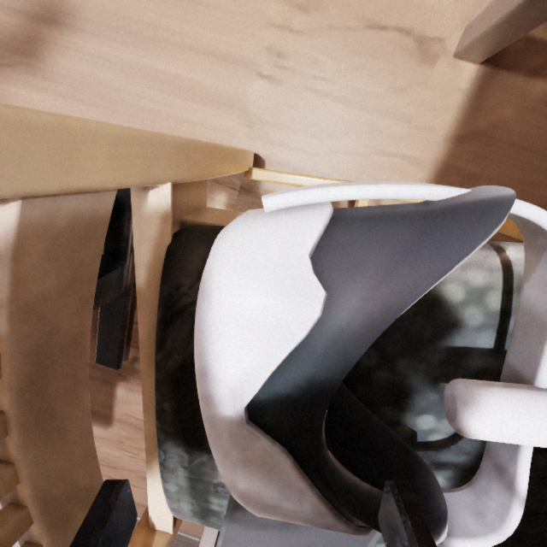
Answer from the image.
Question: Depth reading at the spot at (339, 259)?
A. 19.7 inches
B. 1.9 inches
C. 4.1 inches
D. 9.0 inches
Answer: C.

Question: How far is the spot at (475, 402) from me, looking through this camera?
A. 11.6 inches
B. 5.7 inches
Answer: B.

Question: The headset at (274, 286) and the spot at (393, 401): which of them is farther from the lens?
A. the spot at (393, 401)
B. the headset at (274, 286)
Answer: A.

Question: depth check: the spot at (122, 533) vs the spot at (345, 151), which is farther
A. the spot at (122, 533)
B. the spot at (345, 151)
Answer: B.

